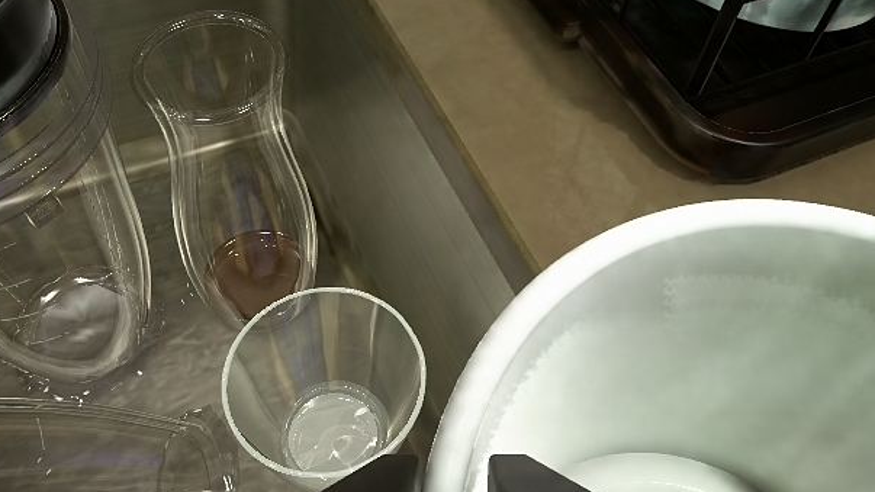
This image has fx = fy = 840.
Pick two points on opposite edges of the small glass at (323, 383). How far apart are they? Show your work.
Actual size: about 7.5 cm
Edges: (232, 430), (416, 336)
Apparent size = sqrt((416 - 232)^2 + (430 - 336)^2) = 207 px
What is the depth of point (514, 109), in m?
0.260
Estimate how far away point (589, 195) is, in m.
0.242
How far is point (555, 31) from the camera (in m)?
0.272
